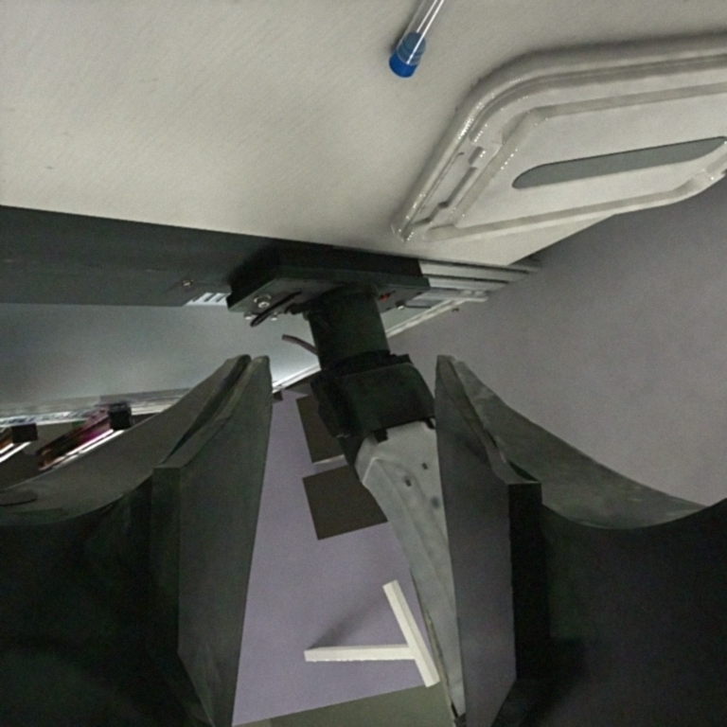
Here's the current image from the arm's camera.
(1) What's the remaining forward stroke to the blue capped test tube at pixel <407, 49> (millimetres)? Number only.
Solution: 197
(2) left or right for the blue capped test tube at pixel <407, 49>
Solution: right
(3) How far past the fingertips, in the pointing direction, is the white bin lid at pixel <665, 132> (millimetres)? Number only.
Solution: 288
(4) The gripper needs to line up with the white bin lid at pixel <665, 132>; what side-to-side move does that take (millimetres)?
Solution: right 200
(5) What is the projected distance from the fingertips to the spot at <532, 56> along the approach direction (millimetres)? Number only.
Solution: 238
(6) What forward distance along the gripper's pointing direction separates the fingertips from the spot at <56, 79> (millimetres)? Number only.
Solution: 162
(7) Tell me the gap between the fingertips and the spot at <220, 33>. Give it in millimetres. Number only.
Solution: 192
